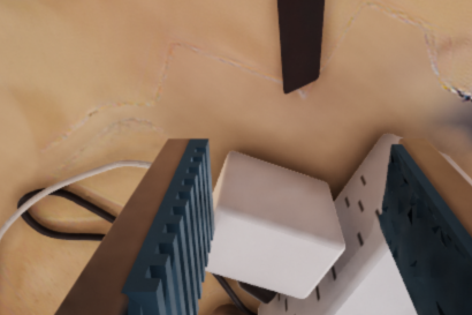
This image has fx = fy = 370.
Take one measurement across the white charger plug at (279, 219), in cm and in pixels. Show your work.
Real size ≈ 5.3 cm
Opposite edges: (257, 286), (295, 171)
Size in the image = √((295 − 257)² + (286 − 171)²) = 121 px
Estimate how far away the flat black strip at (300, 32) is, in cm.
15.5
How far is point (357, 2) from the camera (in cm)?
15.1
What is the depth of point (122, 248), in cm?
4.8
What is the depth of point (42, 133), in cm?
17.3
